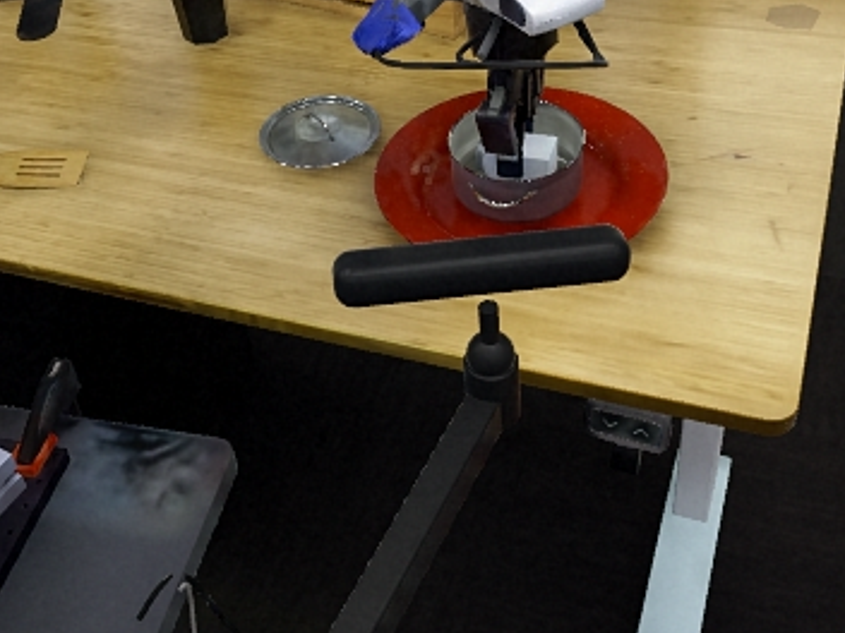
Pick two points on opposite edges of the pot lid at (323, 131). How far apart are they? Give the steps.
Physical size: about 11.9 cm
Endpoints: (259, 131), (378, 131)
Apparent size = 378 - 259 = 119 px
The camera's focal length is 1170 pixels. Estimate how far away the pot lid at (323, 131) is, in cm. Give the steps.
Depth = focal length * physical size / apparent size = 1170 * 11.9 / 119 = 117.0 cm
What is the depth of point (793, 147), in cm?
104.9
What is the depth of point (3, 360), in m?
1.502
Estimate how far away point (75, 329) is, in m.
1.476
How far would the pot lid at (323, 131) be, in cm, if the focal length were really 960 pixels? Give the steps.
Depth = focal length * physical size / apparent size = 960 * 11.9 / 119 = 96.0 cm
